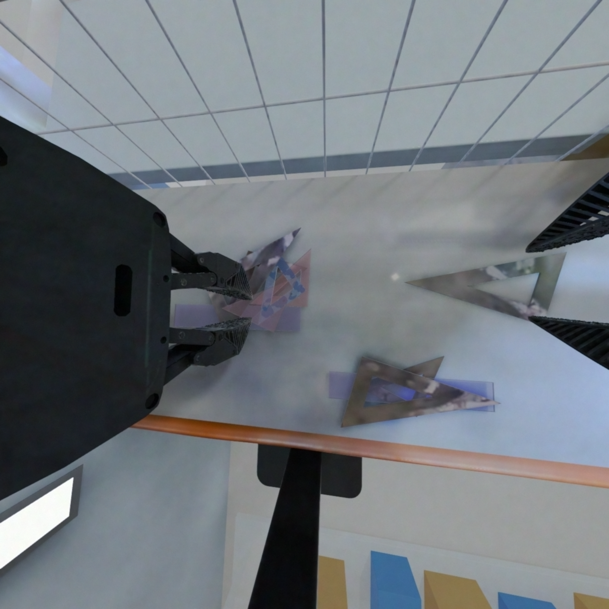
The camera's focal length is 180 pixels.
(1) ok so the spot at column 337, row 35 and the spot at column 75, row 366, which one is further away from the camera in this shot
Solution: Farther: the spot at column 337, row 35
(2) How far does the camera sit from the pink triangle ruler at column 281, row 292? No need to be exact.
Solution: Estimated at 8 in.
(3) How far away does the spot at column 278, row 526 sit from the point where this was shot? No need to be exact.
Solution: Around 21 in.
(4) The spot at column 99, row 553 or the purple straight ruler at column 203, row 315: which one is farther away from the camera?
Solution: the spot at column 99, row 553
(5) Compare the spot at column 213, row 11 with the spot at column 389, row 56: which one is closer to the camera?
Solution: That's the spot at column 389, row 56.
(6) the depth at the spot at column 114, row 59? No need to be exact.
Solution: It's roughly 11 in from the lens.
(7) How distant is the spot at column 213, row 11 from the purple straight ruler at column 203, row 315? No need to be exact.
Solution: roughly 17 in
